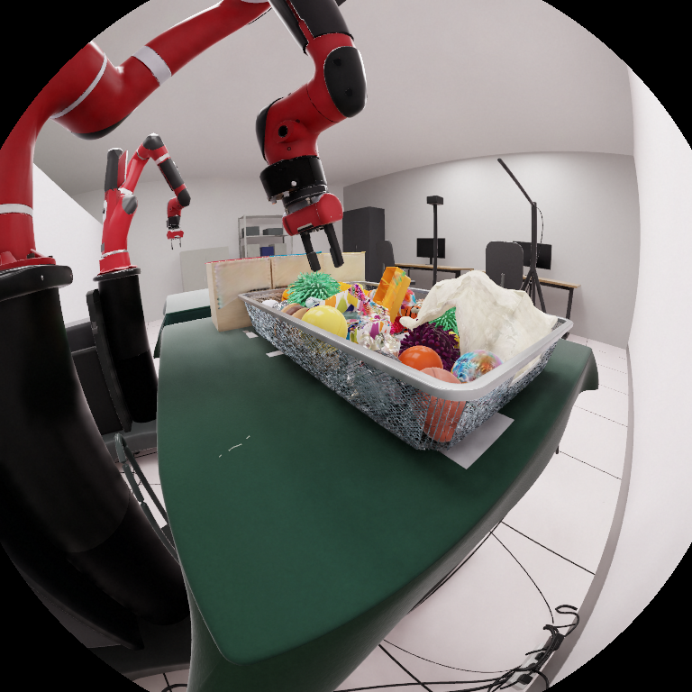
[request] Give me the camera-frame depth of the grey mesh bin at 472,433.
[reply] 0.211 meters
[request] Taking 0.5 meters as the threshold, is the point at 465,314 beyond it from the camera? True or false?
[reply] False
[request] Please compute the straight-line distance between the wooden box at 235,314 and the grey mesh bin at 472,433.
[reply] 0.507 meters
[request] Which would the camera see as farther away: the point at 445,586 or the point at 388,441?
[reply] The point at 445,586
